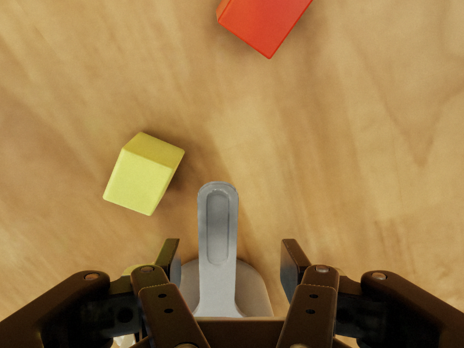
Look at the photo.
1. What direction, left or right, puts the gripper in line with the spot at pixel (397, 136)?
[A] left [B] right
B
2. Sideways distance, fingertips to the spot at pixel (404, 163)?
[A] 10.8 cm to the left [B] 10.8 cm to the right
B
3. does the spot at pixel (268, 159) fall within 13 cm of gripper tips
[A] No [B] Yes
B
